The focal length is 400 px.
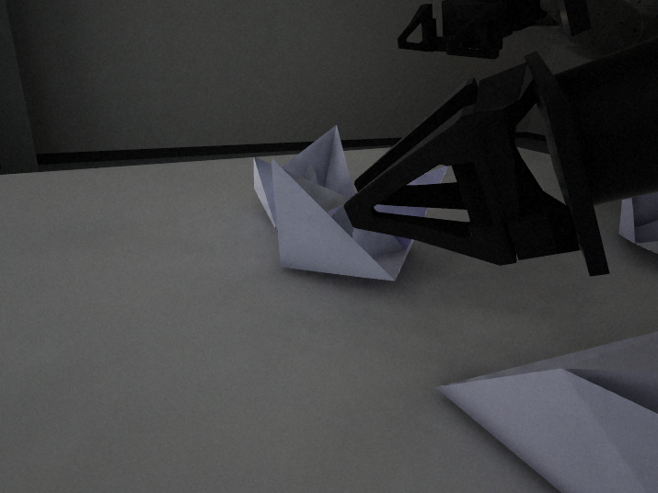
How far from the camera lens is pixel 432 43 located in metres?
0.623

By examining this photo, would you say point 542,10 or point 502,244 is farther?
point 542,10

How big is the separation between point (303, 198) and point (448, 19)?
0.519 meters

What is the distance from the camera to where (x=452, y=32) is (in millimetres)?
615

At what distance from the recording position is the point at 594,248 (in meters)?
0.144

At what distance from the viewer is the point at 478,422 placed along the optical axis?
17.6 cm

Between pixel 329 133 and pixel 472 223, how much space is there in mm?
265

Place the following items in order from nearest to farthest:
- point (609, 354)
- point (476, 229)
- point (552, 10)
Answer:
point (609, 354), point (476, 229), point (552, 10)

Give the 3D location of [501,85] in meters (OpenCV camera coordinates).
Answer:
(0.077, -0.072, 0.181)

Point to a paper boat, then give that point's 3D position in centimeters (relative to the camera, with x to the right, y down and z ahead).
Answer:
(305, 250), at (-1.4, 0.2, 26.6)

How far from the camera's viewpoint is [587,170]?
0.152m

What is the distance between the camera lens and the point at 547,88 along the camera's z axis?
0.139m

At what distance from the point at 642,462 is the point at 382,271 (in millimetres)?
152

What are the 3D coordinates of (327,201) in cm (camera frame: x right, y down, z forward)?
(0.0, -3.9, 33.8)

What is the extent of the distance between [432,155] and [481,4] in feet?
1.605

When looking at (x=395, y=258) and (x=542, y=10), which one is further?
(x=542, y=10)

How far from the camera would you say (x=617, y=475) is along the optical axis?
0.126 m

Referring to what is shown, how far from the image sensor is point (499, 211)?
0.164 meters
